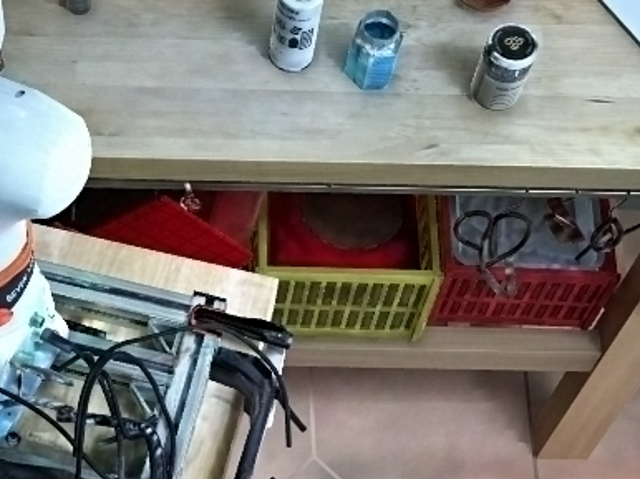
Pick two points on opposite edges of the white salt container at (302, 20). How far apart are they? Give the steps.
Actual size ≈ 4.9 cm
Edges: (272, 31), (316, 38)
Size in pixels = √((316 - 272)² + (38 - 31)²) = 45 px
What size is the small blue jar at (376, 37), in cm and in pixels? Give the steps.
Actual size ≈ 8.9 cm
Edges: (362, 89), (385, 10)
Size in pixels = √((385 - 362)² + (89 - 10)²) = 82 px
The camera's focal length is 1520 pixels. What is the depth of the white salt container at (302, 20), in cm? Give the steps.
Depth = focal length × actual size / size in pixels = 1520 × 4.9 / 45 = 165.5 cm
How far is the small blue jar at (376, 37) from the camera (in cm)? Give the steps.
Depth = focal length × actual size / size in pixels = 1520 × 8.9 / 82 = 165.0 cm
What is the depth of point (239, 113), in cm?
167.9
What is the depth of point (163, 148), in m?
1.66
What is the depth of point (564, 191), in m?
1.76
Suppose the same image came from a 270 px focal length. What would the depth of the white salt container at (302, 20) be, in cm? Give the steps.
Depth = focal length × actual size / size in pixels = 270 × 4.9 / 45 = 29.4 cm
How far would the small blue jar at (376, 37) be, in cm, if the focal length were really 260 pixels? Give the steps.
Depth = focal length × actual size / size in pixels = 260 × 8.9 / 82 = 28.2 cm
